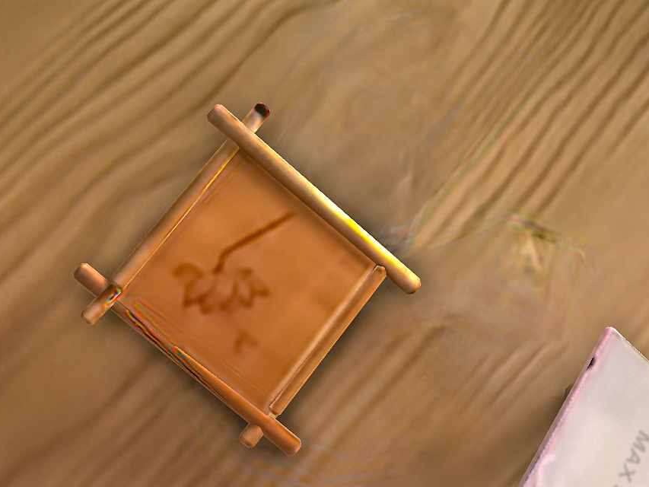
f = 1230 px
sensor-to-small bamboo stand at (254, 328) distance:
39cm
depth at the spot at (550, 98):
42cm
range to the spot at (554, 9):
43cm
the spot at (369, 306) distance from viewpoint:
41cm
